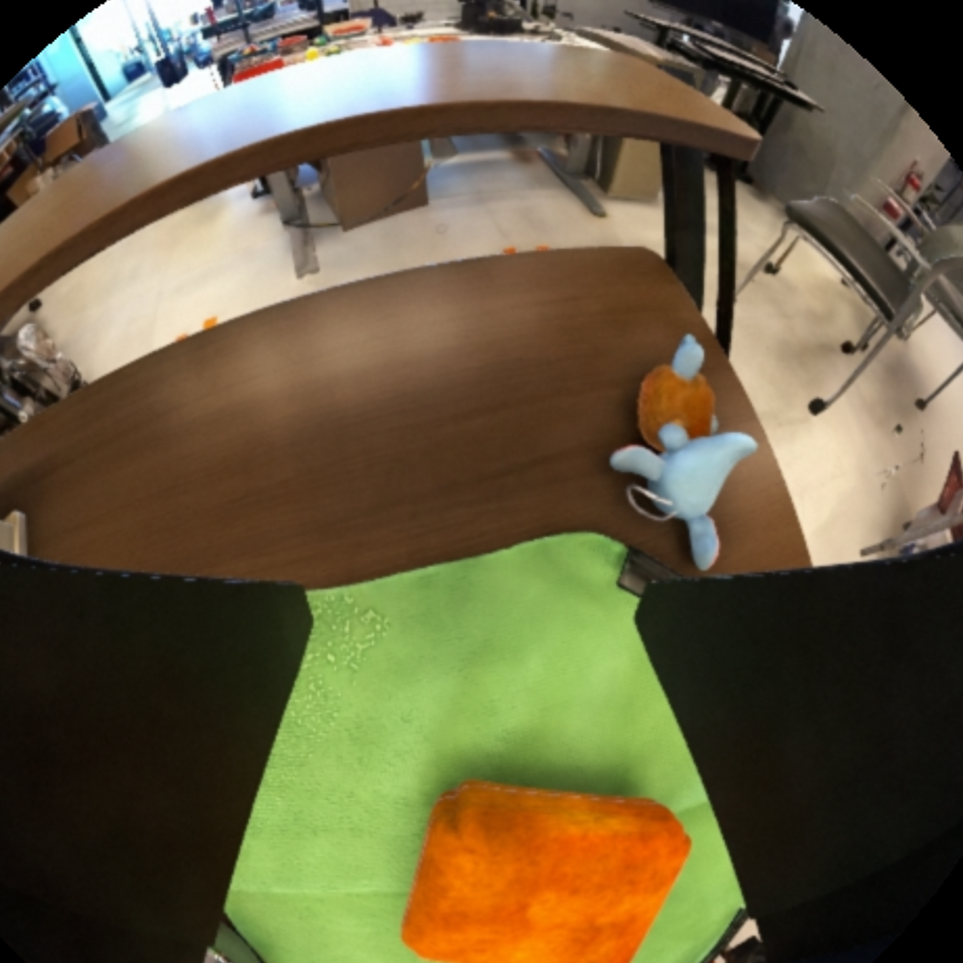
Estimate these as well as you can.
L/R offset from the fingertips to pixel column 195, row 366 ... 16.4 cm to the left
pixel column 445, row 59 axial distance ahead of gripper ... 16.3 cm
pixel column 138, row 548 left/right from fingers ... 17.7 cm to the left
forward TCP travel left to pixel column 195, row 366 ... 17.4 cm
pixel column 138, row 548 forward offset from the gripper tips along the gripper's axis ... 8.8 cm
